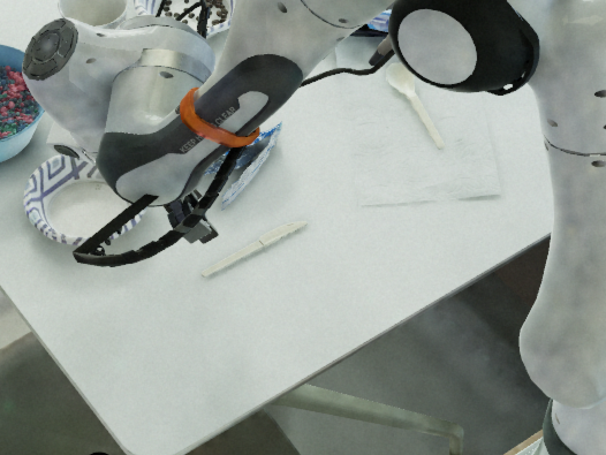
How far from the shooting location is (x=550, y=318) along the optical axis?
1424mm

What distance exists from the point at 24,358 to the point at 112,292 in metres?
0.362

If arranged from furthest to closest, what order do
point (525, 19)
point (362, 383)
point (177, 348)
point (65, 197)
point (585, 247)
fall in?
point (362, 383) > point (65, 197) > point (177, 348) > point (585, 247) > point (525, 19)

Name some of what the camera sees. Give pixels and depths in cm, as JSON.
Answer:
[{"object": "cream knife", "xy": [282, 233], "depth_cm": 200.0}, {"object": "snack wrapper", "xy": [269, 136], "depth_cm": 207.6}]

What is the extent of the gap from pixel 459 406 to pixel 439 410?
3.4 centimetres

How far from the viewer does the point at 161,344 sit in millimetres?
1899

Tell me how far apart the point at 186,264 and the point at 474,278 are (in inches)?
13.44

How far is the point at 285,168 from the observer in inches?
81.56

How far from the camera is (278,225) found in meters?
2.014

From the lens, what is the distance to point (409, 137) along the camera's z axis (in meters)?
2.106

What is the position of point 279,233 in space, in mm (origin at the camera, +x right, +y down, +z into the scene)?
(-28, 7, 2001)

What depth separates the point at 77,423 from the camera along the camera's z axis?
219.4 centimetres

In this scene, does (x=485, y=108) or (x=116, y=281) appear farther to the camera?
(x=485, y=108)

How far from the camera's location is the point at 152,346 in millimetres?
1898

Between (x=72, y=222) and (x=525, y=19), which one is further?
(x=72, y=222)

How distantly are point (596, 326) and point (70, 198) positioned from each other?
0.831 meters

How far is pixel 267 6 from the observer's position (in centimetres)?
142.2

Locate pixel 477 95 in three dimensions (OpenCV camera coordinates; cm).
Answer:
(22.5, -17.1, 215.4)
